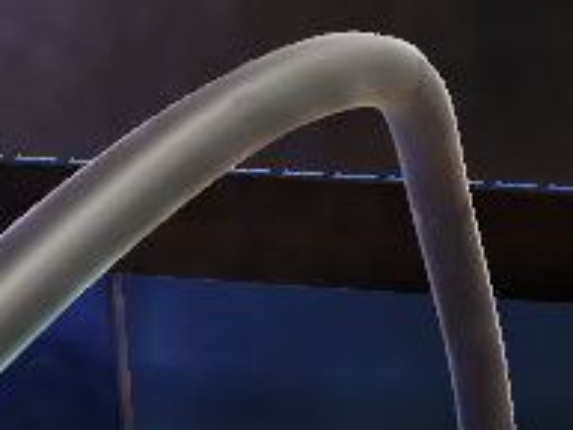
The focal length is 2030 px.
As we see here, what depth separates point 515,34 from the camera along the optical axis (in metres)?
0.351

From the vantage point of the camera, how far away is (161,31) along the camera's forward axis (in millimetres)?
356

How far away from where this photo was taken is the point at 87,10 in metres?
0.364

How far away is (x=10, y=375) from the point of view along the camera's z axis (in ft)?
1.176

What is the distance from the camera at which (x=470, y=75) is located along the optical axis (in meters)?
0.339

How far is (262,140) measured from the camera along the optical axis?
6.65 inches

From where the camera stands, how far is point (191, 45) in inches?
13.82
